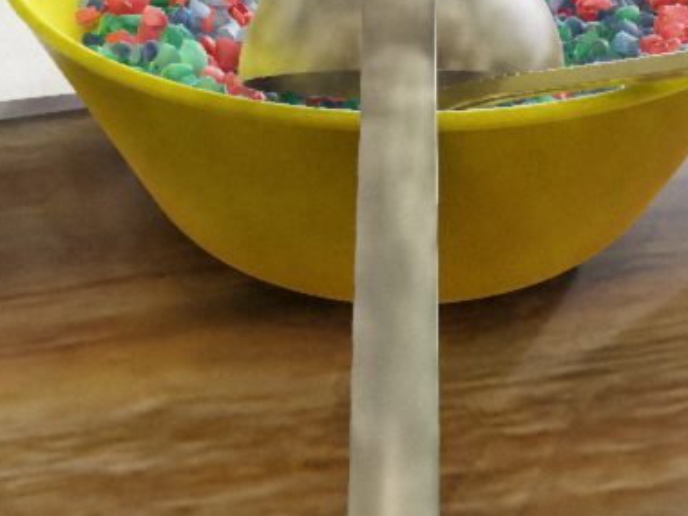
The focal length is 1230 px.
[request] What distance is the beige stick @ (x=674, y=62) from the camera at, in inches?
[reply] It's about 7.4 inches away.
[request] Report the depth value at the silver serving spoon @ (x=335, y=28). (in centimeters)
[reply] 21.0 centimeters, roughly.
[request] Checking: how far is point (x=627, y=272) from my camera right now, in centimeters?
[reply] It's about 27.5 centimeters away.
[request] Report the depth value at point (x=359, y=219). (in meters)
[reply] I'd estimate 0.188 meters.
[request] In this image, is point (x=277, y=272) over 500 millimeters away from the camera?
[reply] no
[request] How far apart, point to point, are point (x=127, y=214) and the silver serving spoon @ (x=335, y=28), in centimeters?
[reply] Around 10.3 centimeters, point to point.
